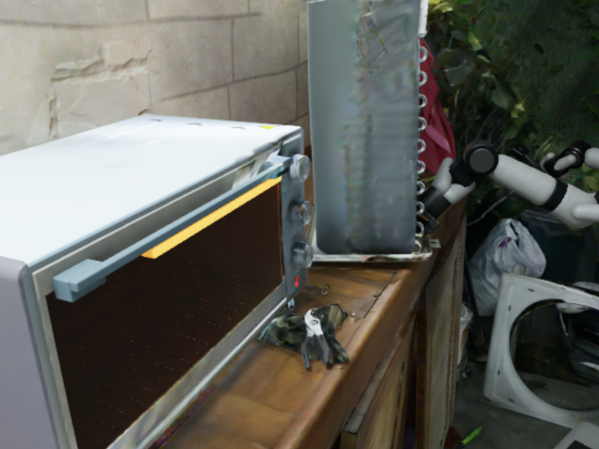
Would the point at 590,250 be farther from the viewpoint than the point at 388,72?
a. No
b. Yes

b

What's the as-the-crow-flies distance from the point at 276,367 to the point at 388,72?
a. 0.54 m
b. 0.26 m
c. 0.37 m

a

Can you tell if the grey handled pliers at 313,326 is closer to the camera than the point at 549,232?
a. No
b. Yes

b

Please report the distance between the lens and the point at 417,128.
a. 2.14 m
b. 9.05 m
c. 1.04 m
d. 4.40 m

c

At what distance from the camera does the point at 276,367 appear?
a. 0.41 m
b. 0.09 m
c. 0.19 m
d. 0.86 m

d

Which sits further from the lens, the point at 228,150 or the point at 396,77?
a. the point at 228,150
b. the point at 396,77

b

